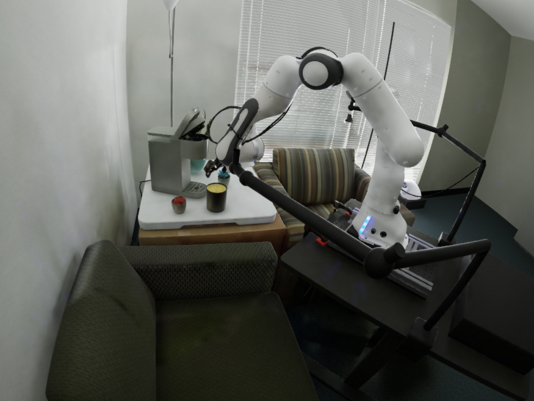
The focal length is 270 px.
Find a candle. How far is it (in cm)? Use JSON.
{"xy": [215, 193], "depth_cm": 107.6}
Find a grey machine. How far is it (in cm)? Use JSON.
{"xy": [174, 171], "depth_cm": 116.7}
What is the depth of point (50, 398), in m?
0.337
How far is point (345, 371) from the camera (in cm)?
108.3
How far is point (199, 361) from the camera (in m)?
0.753
